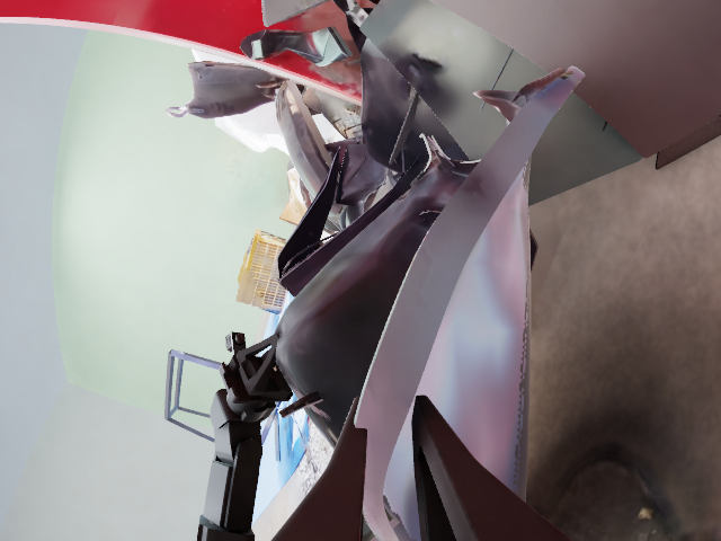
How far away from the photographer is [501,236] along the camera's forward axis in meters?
0.204

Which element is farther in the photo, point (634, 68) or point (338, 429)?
point (338, 429)

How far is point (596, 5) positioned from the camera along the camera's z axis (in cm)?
17.0

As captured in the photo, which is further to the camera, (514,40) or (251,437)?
(251,437)

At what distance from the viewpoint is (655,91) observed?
21.0 cm

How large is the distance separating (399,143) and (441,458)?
510 mm

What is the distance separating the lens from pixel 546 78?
0.751 ft

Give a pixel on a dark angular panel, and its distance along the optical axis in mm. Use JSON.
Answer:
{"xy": [319, 206], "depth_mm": 683}

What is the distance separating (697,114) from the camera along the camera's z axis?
19.8 centimetres

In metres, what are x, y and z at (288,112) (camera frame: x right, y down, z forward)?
(-0.180, -0.398, 0.762)

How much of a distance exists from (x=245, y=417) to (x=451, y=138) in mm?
516

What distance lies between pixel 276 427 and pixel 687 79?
1720mm

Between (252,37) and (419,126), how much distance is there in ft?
1.157

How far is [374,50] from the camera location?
433 mm

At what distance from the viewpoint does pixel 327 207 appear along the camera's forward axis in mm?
691

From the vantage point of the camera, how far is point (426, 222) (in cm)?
40.3

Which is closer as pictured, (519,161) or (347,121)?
(519,161)

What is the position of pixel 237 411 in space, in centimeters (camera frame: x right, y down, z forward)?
(-18.1, 20.7, 43.7)
